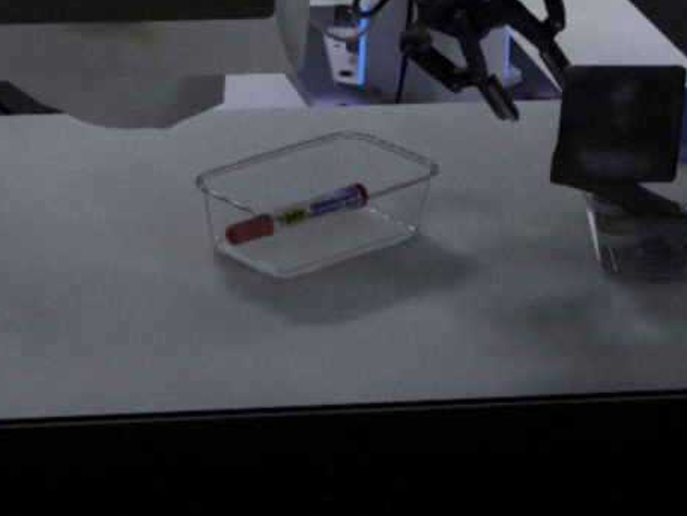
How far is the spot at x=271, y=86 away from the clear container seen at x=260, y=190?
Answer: approximately 70 centimetres
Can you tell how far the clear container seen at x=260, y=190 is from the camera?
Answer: approximately 278 centimetres
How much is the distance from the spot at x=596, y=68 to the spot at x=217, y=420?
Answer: approximately 36 centimetres
